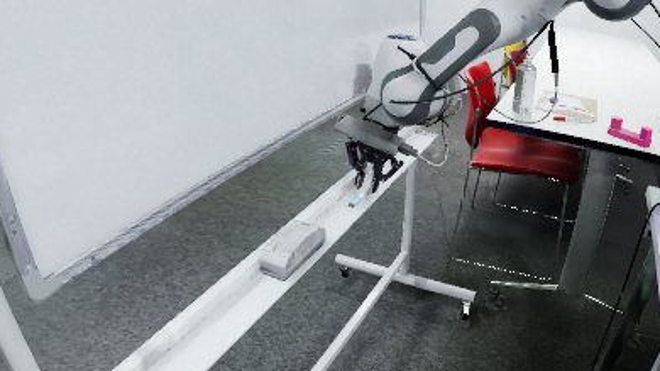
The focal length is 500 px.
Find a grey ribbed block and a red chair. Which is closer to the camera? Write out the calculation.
Grey ribbed block: pixel (302, 243), depth ~ 85.6 cm
Red chair: pixel (555, 160), depth ~ 184.9 cm
Compare the depths: 85.6 < 184.9
Answer: grey ribbed block
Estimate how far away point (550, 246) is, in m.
2.111
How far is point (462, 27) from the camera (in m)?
0.733
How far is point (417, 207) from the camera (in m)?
2.446
